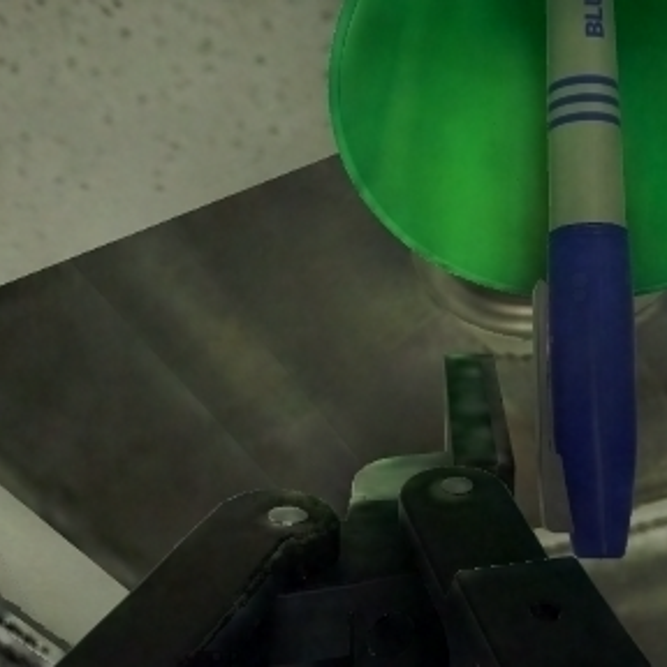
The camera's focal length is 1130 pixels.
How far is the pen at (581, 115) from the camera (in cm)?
17.0
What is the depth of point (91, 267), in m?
0.43
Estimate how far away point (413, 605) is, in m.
0.12
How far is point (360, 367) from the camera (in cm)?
52.2
